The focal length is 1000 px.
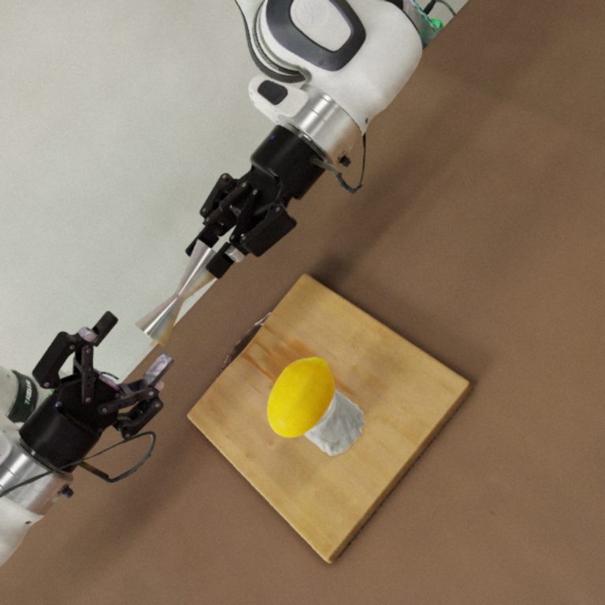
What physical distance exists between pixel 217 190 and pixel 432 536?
17.78 inches

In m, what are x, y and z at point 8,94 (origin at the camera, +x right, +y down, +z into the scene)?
(-0.522, -0.368, 1.774)

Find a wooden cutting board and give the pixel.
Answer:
(312, 504)

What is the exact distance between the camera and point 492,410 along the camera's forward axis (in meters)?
1.035

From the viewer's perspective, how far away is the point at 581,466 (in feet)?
3.087

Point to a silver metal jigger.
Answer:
(199, 277)

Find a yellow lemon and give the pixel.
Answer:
(305, 393)

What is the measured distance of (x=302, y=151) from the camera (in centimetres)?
108.1

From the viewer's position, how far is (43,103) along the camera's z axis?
1.811 m

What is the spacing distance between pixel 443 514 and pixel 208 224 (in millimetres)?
406

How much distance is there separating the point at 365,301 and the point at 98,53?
2.844 ft

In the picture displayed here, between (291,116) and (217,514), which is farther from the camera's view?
(217,514)

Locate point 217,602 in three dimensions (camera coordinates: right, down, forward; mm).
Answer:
(-94, 334, 1114)

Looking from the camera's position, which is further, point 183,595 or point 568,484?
point 183,595

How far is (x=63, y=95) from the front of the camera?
1822 millimetres

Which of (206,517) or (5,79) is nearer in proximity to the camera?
(206,517)

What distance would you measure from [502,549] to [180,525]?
0.432m

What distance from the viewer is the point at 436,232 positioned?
122.0 centimetres

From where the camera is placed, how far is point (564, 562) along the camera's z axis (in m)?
0.900

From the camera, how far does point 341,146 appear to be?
43.07 inches
